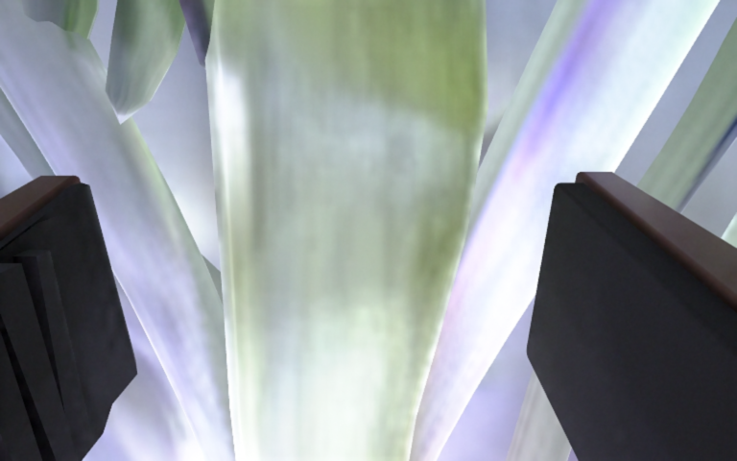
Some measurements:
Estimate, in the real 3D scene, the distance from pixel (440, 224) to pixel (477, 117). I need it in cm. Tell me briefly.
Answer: They're about 1.3 cm apart.
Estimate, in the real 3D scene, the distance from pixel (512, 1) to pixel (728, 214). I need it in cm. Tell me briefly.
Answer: They're about 8.5 cm apart.
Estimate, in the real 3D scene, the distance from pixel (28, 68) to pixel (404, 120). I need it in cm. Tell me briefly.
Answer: They're about 7.6 cm apart.
